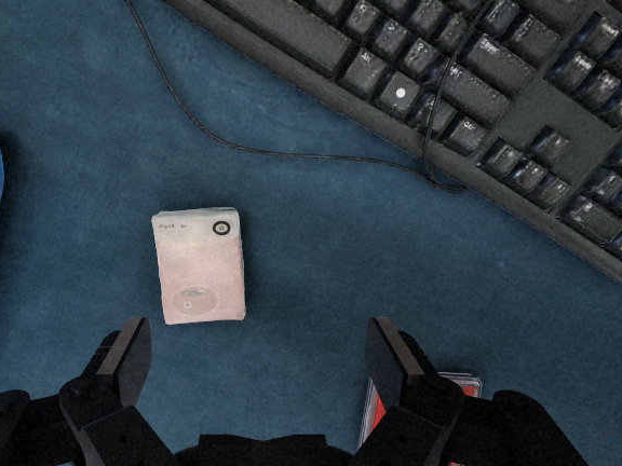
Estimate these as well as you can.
Q: How far is it, along the gripper's heading, from the fingertips to the small rectangular pack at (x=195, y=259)? A rough figure will do. Tell me briefly.
A: That'd be 9 cm.
Q: How far is it, along the gripper's heading, from the fingertips to the spot at (x=306, y=121)? A rough figure will do. Tell me briefly.
A: That'd be 11 cm.
Q: How far is it, along the gripper's heading, from the fingertips to the spot at (x=573, y=346)? A rough figure will do. Tell me briefly.
A: That'd be 11 cm.
Q: How far is it, along the gripper's heading, from the fingertips to the spot at (x=310, y=137)? A rough figure will do. Tell me briefly.
A: That'd be 11 cm.
Q: Left or right: which way must the jaws travel to line up with the small rectangular pack? Tell me briefly.
A: Left, as far as I can tell.
